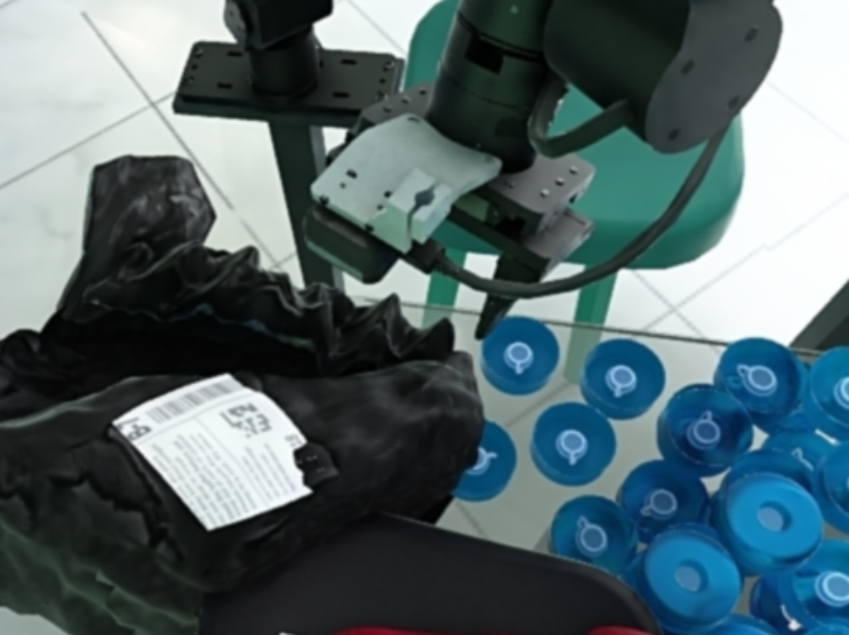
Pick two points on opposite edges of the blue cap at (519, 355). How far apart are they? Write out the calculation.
Real size ≈ 6.1 cm
Edge pixels: (519, 315), (519, 394)
Apparent size = 394 - 315 = 79 px
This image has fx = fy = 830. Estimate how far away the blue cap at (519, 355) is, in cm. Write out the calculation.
Distance = focal length * real size / apparent size = 830 * 6.1 / 79 = 64.1 cm
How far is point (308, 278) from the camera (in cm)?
106.2
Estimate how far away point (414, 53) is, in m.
0.814
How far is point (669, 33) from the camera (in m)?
0.266
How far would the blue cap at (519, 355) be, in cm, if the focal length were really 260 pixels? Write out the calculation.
Distance = focal length * real size / apparent size = 260 * 6.1 / 79 = 20.1 cm
